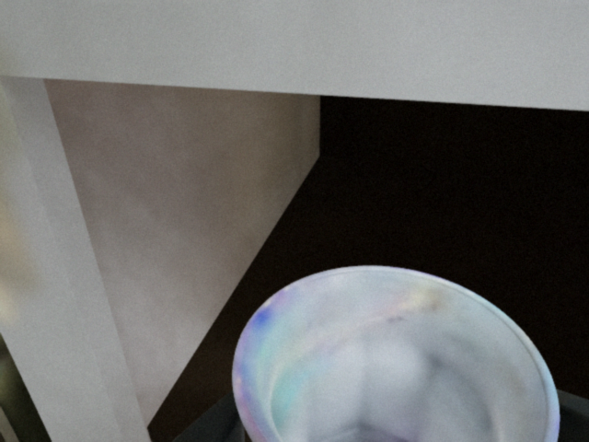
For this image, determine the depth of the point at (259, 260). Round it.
About 55cm.
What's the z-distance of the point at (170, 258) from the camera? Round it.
About 36cm.
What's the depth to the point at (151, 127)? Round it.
About 31cm.
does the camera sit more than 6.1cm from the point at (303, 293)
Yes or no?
Yes.
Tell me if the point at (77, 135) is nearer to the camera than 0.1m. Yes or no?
No.
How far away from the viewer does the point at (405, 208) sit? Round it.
About 66cm.
